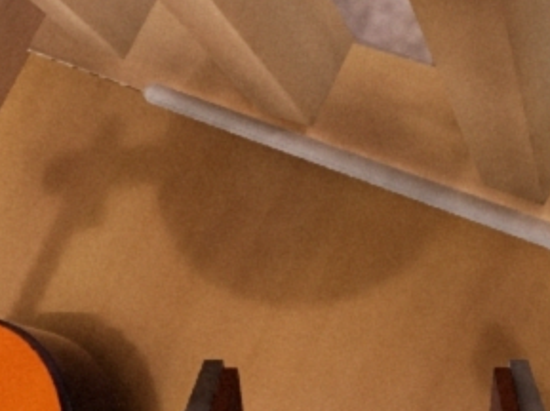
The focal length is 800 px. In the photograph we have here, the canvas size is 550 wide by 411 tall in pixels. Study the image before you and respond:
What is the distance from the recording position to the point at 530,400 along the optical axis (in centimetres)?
13.9

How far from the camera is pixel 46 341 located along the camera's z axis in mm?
305

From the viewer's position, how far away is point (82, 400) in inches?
11.49

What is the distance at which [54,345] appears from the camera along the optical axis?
306 millimetres

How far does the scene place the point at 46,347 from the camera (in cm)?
29.9

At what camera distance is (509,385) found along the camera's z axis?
144 millimetres

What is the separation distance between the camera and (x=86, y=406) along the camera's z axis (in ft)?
0.958
